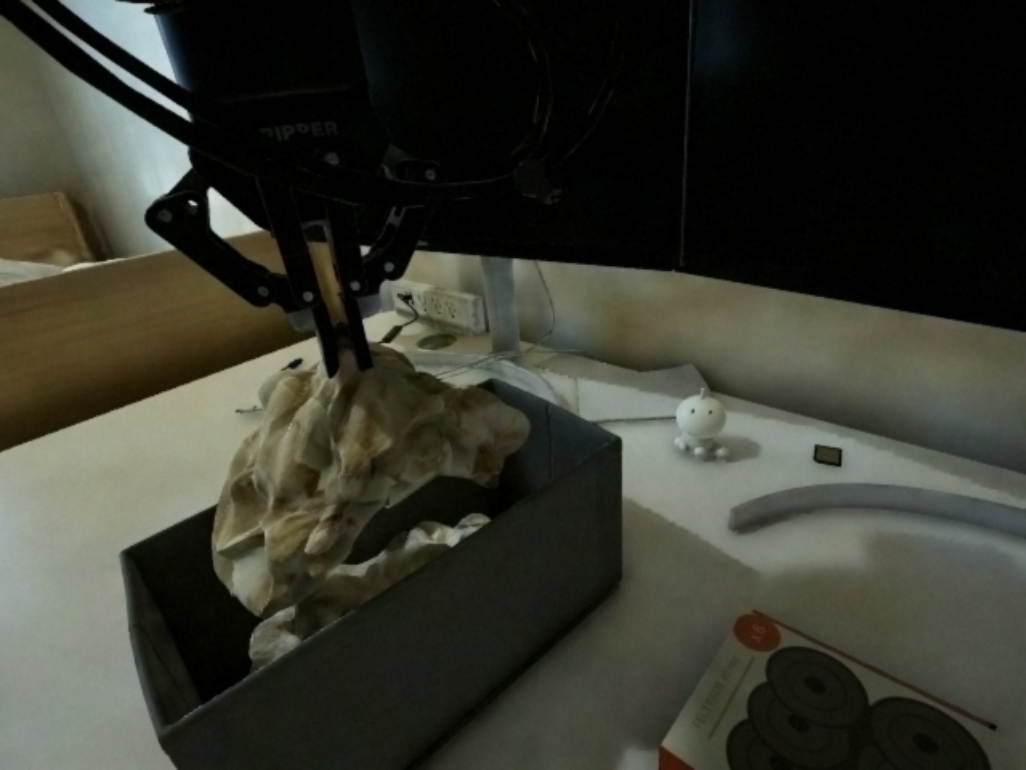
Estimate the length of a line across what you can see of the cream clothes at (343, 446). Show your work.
True size ≈ 15.6 cm
Edge pixels: (213, 523), (452, 383)
Apparent size = √((452 − 213)² + (523 − 383)²) = 277 px
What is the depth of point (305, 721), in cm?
25.7
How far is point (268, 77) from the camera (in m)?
0.202
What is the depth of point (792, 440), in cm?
57.6
